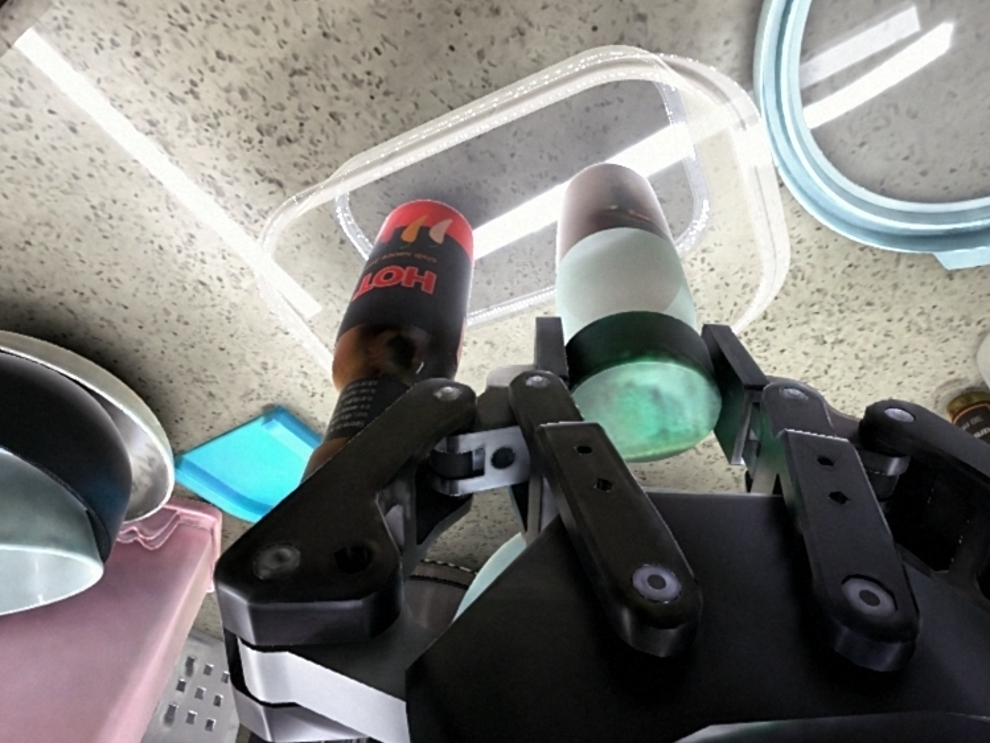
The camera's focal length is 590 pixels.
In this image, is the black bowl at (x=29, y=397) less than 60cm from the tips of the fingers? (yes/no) Yes.
